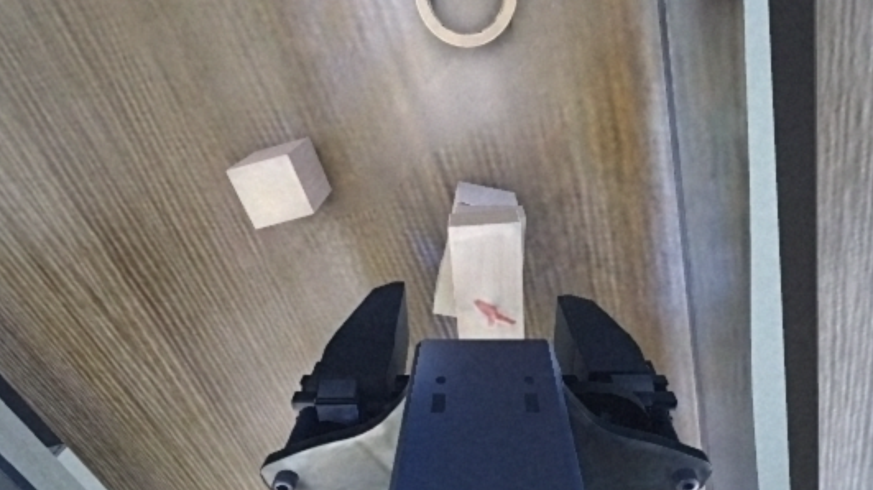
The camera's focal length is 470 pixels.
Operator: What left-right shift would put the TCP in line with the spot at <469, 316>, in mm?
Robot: left: 5
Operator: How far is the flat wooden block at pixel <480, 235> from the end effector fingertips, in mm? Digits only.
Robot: 31
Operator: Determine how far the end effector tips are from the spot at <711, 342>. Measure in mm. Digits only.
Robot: 175
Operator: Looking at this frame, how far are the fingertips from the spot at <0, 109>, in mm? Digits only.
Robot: 243
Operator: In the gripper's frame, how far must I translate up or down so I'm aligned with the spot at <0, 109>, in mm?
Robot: up: 55
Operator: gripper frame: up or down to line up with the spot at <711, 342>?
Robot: down
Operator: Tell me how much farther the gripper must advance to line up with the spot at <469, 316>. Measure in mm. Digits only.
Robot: 26
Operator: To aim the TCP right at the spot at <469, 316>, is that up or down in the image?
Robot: down
